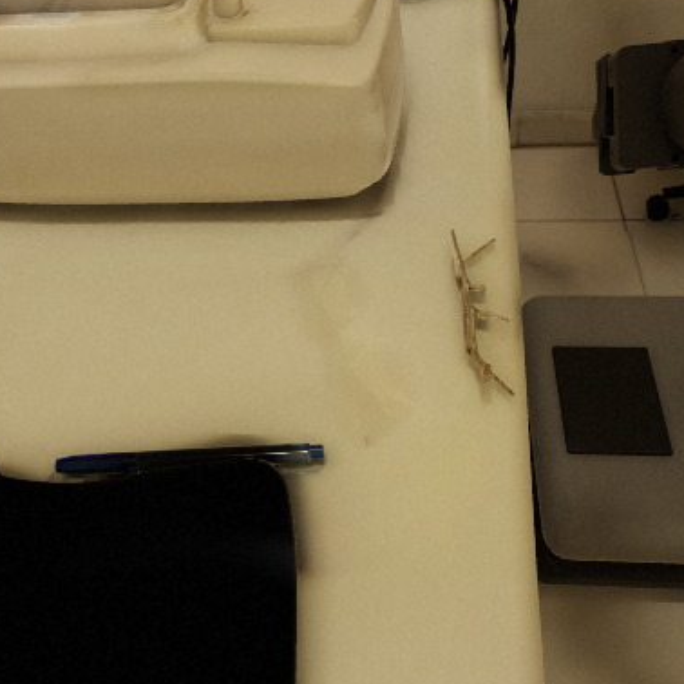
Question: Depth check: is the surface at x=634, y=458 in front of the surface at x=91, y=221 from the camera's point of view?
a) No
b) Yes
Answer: a) No

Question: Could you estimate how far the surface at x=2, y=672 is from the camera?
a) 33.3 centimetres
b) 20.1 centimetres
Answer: a) 33.3 centimetres

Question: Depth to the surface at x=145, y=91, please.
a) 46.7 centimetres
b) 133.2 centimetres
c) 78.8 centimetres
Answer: a) 46.7 centimetres

